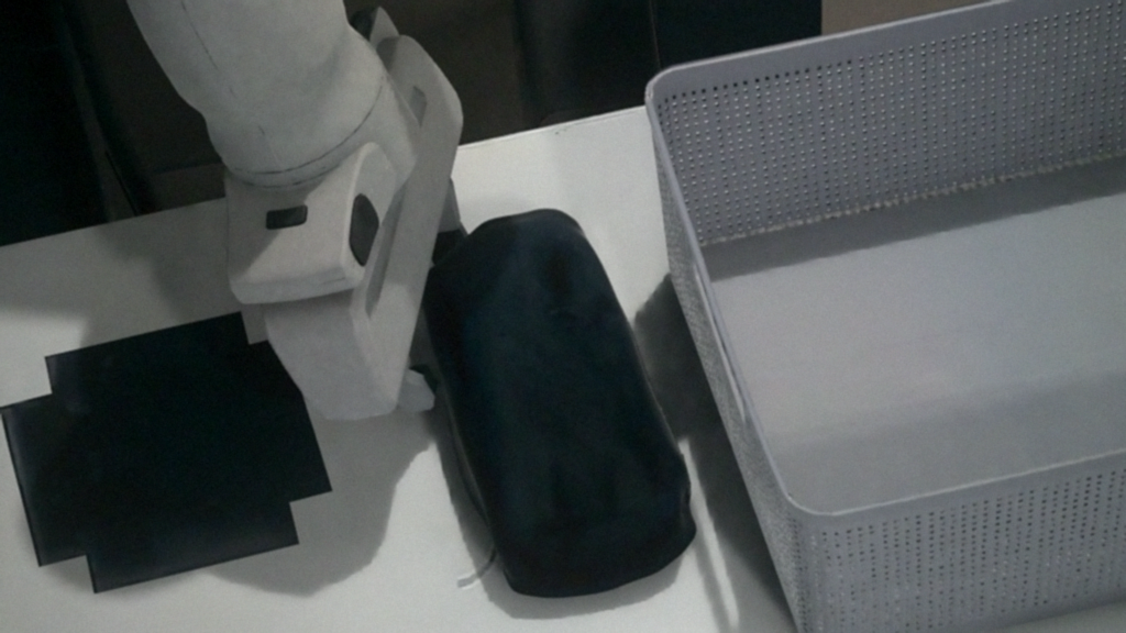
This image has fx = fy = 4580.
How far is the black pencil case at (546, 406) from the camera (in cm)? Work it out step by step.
Real size ~ 10.0 cm
Edges: (453, 445), (645, 366)
Apparent size = sqrt((645 - 453)**2 + (445 - 366)**2) = 208 px
Depth = focal length * real size / apparent size = 4580 * 10.0 / 208 = 220.2 cm
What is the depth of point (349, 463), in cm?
222.8
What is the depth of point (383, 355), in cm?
215.4
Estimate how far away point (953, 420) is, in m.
2.217
